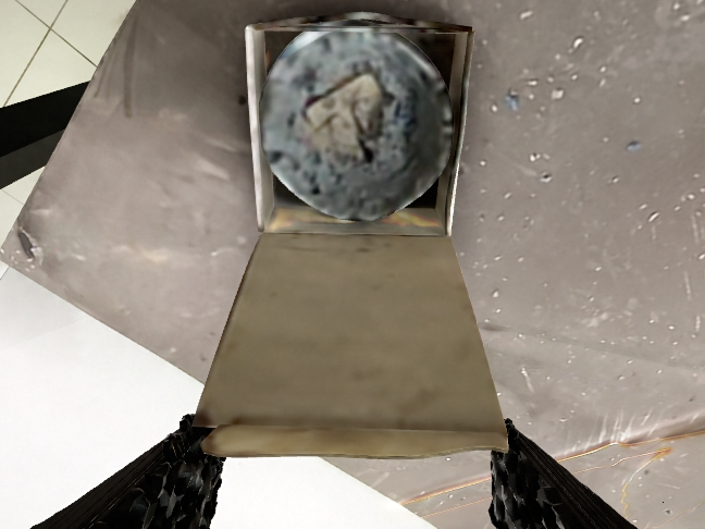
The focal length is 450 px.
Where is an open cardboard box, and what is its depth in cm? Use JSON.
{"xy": [296, 383], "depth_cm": 8.3}
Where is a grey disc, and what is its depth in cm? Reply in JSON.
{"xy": [363, 127], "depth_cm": 12.5}
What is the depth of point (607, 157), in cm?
13.0
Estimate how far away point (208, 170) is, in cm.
13.6
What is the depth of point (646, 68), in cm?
11.9
